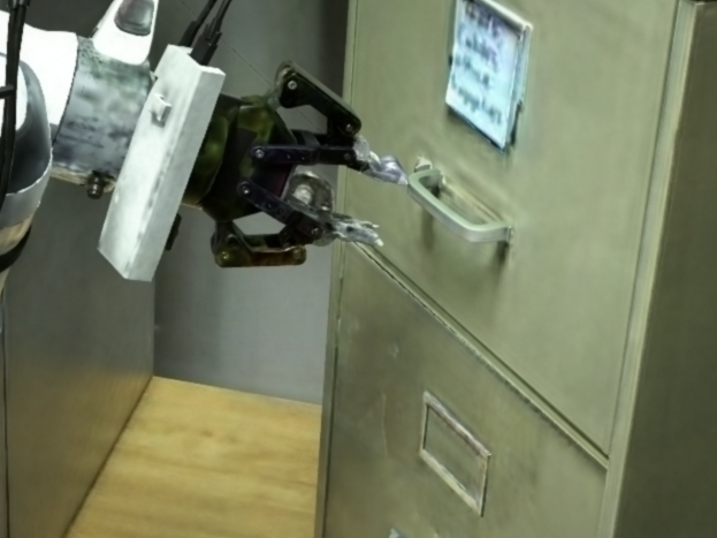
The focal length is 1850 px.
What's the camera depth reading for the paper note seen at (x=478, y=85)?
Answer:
About 119.5 centimetres from the camera.
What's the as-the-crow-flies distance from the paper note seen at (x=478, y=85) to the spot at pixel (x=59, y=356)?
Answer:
62.0 centimetres
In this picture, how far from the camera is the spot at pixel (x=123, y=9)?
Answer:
113.4 centimetres from the camera.
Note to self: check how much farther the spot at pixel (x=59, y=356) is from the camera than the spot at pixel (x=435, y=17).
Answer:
43.3 centimetres behind.
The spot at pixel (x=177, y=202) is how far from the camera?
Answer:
Maybe 107.1 centimetres.
